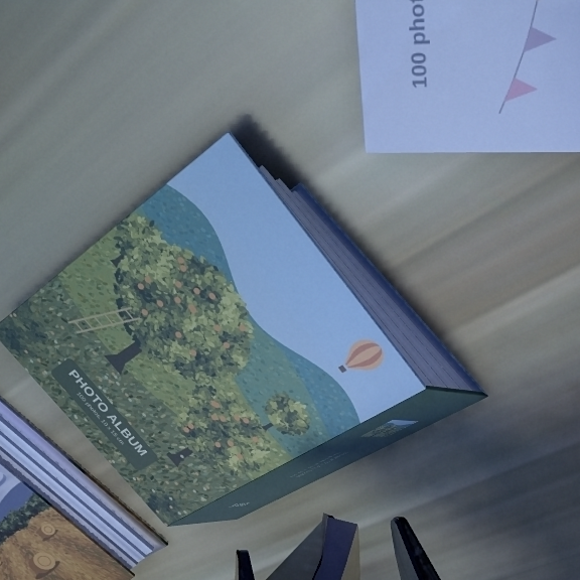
the green garden photo album near (214, 389) fingertip range: 27.4 cm
pixel (238, 406) left-right relation to gripper: Left
sideways move to pixel (118, 568): Left: 17.8 cm
distance from fingertips to pixel (156, 473): 32.6 cm
